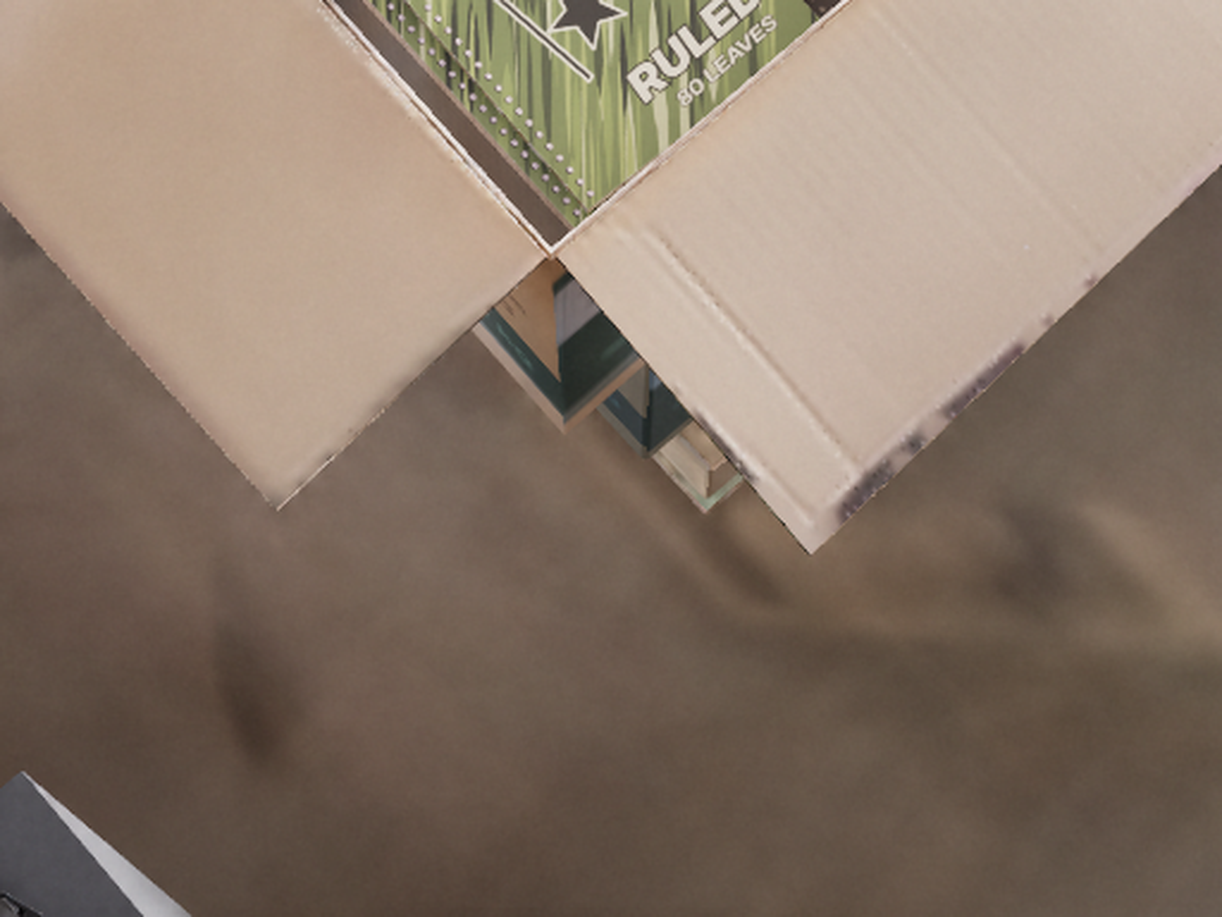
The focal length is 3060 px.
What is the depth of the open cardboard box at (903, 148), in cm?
137.2
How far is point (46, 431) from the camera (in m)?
2.075
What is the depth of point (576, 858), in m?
2.002
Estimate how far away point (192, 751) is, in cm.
202.0
